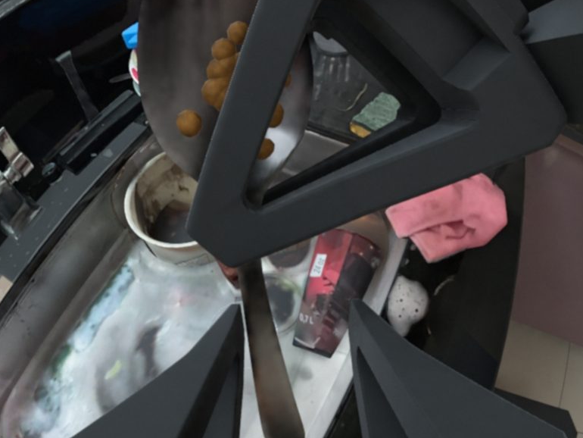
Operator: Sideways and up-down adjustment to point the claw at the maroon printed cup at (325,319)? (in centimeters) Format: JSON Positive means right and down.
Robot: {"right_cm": 4.2, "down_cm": 19.9}
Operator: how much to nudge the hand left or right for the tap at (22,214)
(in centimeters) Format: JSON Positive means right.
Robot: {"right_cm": -30.8}
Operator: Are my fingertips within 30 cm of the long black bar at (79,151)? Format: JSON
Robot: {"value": false}
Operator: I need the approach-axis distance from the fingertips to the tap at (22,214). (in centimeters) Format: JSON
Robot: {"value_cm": 22.4}
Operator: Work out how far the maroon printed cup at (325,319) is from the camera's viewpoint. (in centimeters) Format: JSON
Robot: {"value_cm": 37.5}
